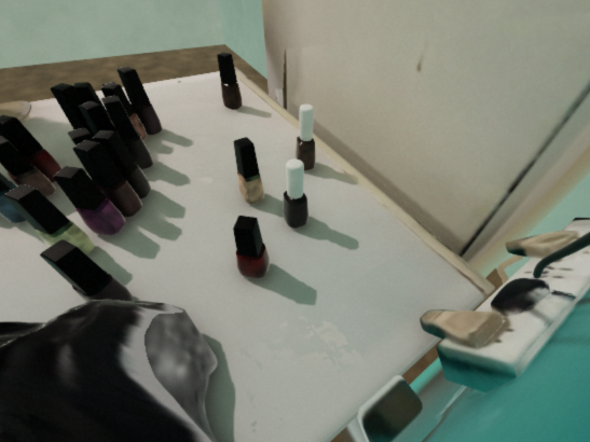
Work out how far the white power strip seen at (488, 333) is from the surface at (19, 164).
0.483 m
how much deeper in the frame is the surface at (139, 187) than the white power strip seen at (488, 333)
0.174 m
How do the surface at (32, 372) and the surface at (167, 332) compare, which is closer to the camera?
the surface at (32, 372)
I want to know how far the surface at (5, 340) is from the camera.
0.181 m
